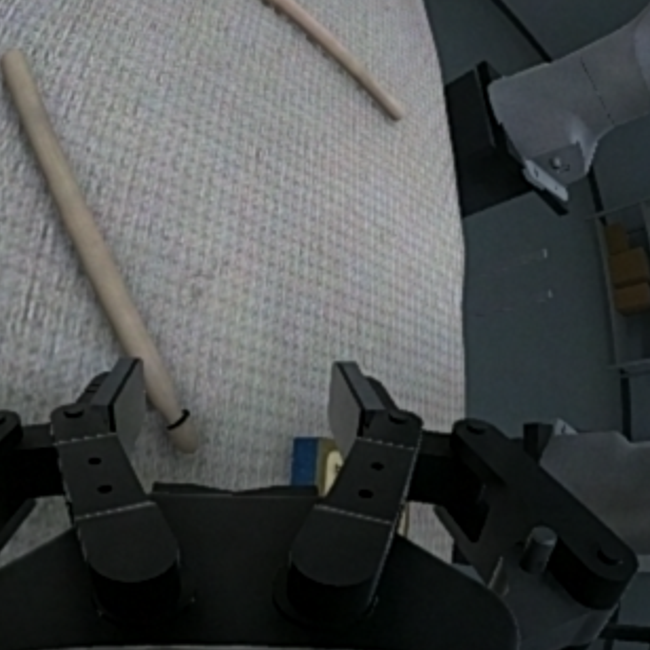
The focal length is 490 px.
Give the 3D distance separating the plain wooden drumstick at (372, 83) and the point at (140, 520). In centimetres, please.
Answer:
41.8 centimetres
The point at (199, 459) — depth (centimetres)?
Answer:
24.0 centimetres
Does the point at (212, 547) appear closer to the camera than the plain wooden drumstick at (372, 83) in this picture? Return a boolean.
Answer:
true
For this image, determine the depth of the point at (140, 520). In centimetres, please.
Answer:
6.0 centimetres
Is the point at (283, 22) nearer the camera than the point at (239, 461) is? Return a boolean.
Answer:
false
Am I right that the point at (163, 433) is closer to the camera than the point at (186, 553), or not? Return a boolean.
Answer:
false
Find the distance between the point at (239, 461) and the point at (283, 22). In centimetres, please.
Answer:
34.8 centimetres
